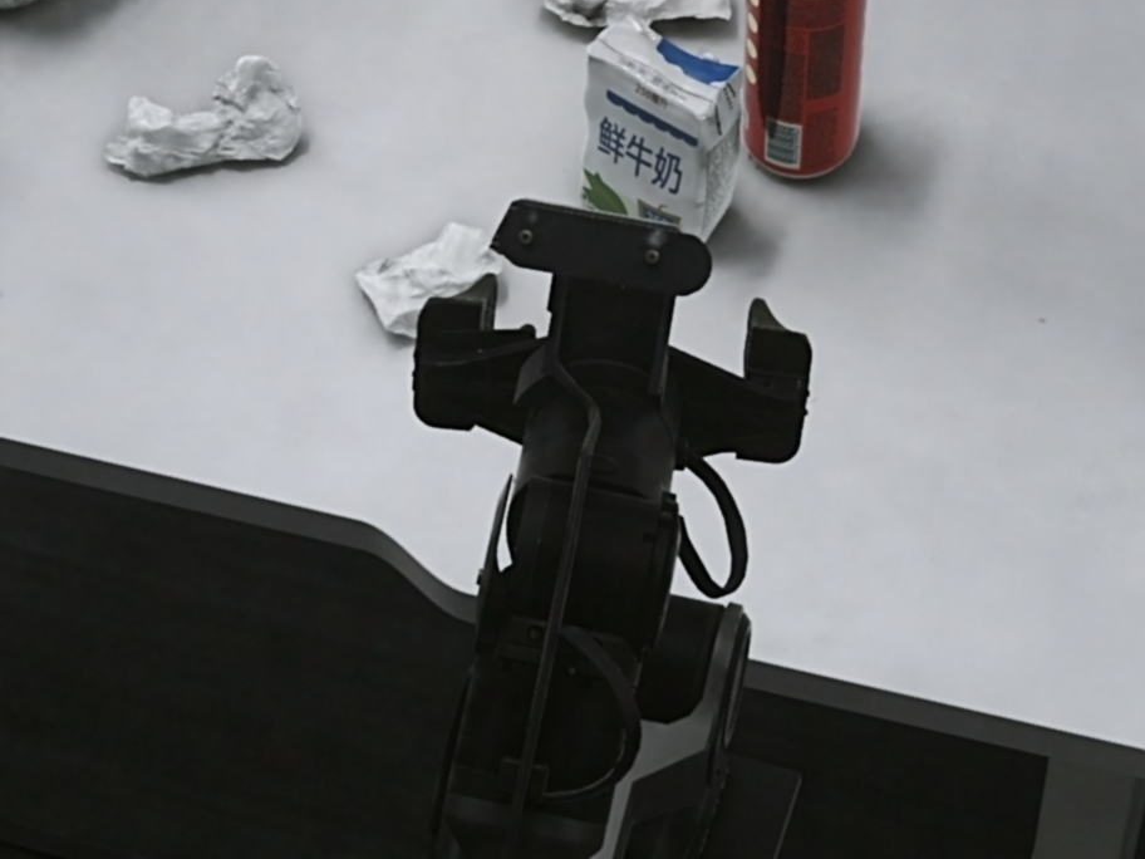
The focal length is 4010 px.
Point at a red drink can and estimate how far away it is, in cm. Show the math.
Pixel: (806, 92)
Opposite edges: (744, 31), (864, 39)
Size in the image = sqrt((864 - 744)**2 + (39 - 31)**2) = 120 px
True size ~ 5.6 cm
Distance from the camera = focal length * true size / size in the image = 4010 * 5.6 / 120 = 187.1 cm
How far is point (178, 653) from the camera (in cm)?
264.5
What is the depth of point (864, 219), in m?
1.93
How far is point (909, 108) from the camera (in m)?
1.97
